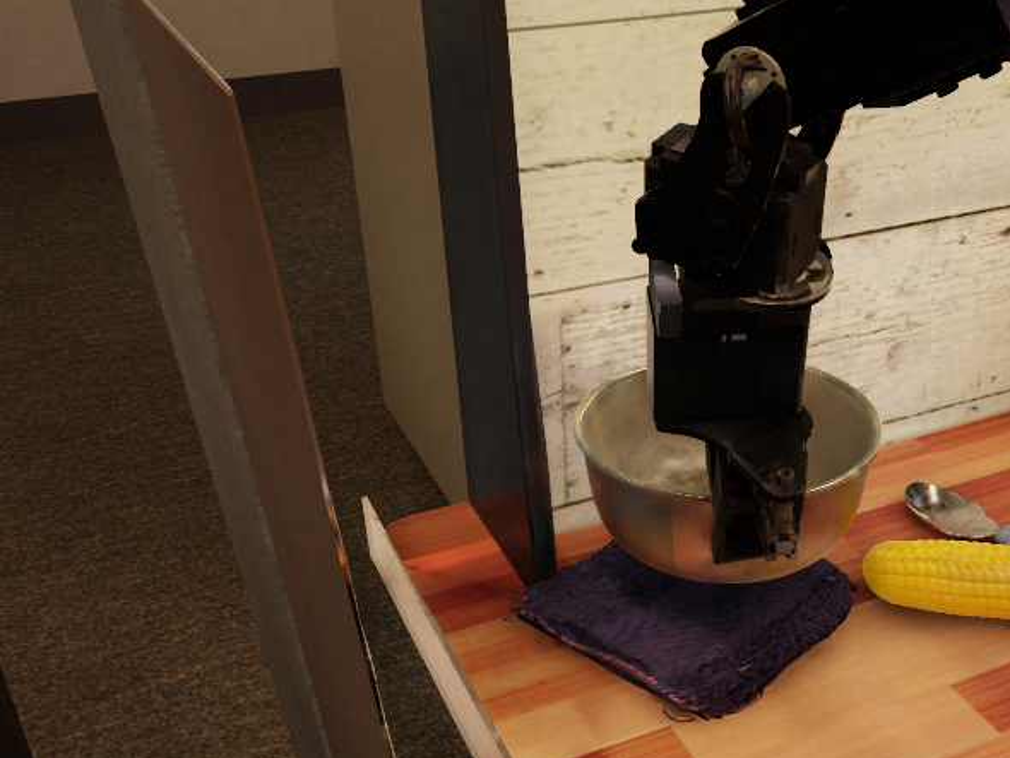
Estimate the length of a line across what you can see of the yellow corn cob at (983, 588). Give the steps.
Real size ≈ 3.1 cm
Edge pixels: (981, 617), (987, 542)
Apparent size = √((987 - 981)² + (617 - 542)²) = 75 px
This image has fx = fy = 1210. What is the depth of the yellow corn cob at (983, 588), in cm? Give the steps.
Depth = focal length · real size / apparent size = 1210 · 3.1 / 75 = 50.0 cm
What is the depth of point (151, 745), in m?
1.184
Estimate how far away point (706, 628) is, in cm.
47.3
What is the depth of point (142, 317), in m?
2.084
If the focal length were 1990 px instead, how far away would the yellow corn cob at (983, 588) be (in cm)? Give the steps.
Depth = focal length · real size / apparent size = 1990 · 3.1 / 75 = 82.3 cm
